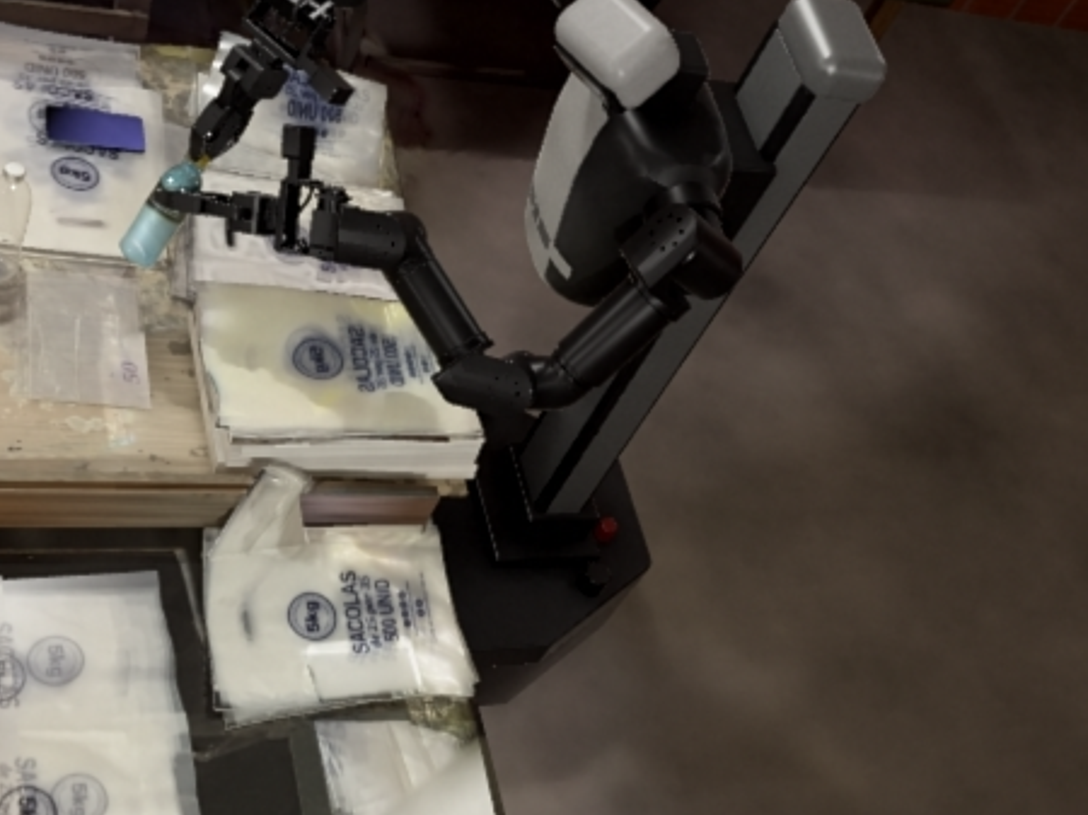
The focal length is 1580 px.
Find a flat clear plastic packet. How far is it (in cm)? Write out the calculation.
Pixel: (73, 325)
Edges: (29, 338), (144, 338)
Size in the image = 144 - 29 = 115 px
Physical size ~ 16.1 cm
Distance = focal length * physical size / size in the image = 1580 * 16.1 / 115 = 221.2 cm
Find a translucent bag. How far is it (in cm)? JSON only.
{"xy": [90, 59], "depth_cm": 258.1}
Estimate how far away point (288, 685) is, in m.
2.125
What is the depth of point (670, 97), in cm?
210.1
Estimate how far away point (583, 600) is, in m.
2.984
